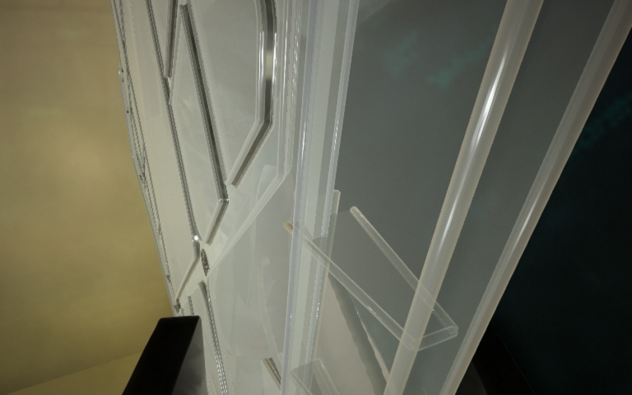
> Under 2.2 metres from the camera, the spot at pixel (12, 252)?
yes
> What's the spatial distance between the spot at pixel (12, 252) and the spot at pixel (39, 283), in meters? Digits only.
0.19
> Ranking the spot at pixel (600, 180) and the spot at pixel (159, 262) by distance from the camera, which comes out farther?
spot at pixel (159, 262)
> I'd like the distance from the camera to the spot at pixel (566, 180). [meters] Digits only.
0.08
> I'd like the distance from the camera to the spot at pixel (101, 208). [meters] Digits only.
1.31
